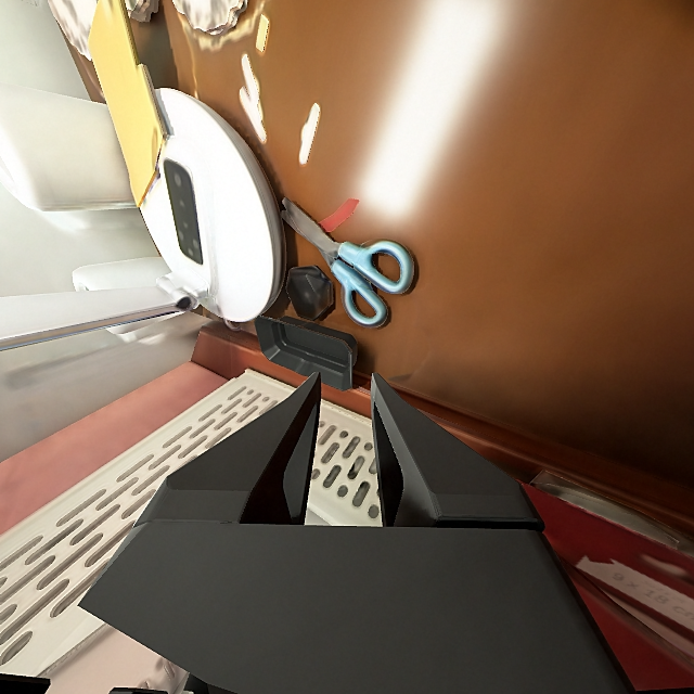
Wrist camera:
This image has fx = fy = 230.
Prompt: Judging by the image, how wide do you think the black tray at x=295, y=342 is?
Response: around 0.054 metres

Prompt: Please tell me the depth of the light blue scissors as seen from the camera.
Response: around 0.170 metres

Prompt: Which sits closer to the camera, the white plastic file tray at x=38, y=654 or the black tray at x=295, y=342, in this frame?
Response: the white plastic file tray

